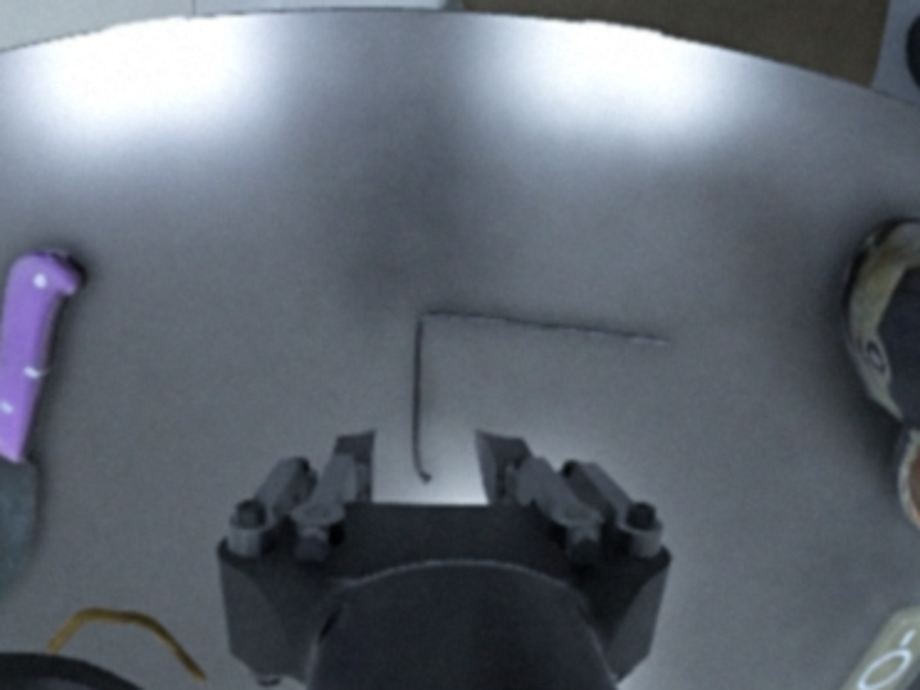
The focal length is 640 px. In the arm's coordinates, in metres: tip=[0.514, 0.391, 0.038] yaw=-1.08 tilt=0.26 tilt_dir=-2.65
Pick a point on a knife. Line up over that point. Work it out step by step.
Knife: pixel (8, 520)
Where the gripper would land: (424, 391)
Error right in the image ≈ -0.226 m
Error up in the image ≈ -0.080 m
Image right, in the arm's axes = (cos(yaw), sin(yaw)) = (cos(-1.08), sin(-1.08)) = (0.471, -0.882)
Image up, in the arm's axes = (-sin(yaw), cos(yaw)) = (0.882, 0.471)
Move = error right × image right + error up × image up = -0.226 × (0.471, -0.882) + (-0.080) × (0.882, 0.471) = (-0.177, 0.162) m
Goal = tip + move = (0.514, 0.391) + (-0.177, 0.162) = (0.337, 0.553) m
Length of the move = √((-0.177)² + 0.162²) = 0.240 m
Lined up before the move (within 0.02 m)? 0.240 ≥ 0.02, so no
